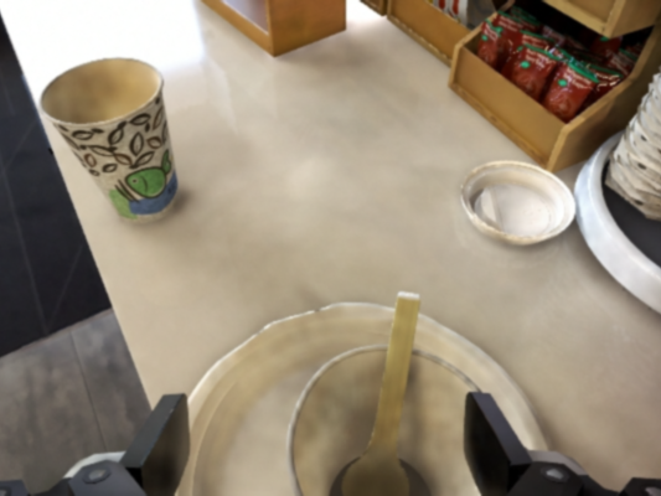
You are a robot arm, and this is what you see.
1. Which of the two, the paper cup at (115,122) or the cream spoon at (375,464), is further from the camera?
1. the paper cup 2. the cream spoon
1.
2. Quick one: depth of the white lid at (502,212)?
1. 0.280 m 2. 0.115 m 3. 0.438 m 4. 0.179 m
3.
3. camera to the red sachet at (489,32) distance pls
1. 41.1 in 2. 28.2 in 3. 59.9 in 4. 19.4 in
4.
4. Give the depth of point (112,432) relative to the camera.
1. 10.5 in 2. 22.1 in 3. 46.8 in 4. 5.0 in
3.
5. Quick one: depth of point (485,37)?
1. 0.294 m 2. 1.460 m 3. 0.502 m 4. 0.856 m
3.
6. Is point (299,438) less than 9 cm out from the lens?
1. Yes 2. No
2.
